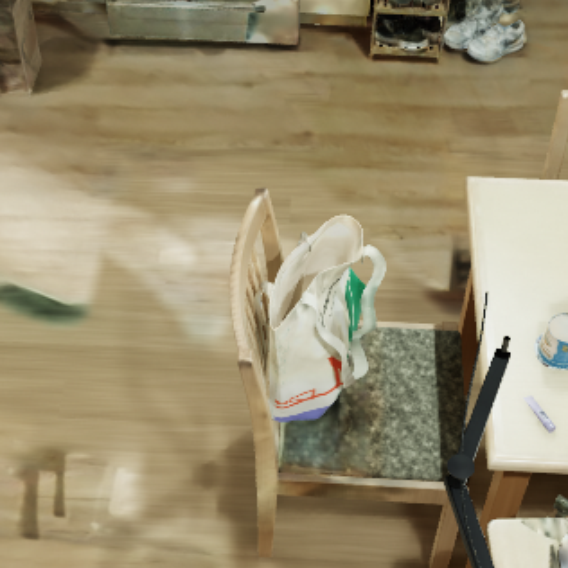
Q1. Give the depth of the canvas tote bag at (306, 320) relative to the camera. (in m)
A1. 2.27 m

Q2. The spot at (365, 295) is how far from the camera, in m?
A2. 2.41 m

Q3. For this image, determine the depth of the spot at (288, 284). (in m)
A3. 2.42 m

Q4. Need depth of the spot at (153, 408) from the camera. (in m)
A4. 3.02 m

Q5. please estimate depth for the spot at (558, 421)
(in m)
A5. 2.10 m

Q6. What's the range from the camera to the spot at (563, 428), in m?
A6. 2.09 m

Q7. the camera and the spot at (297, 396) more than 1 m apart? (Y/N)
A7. Y

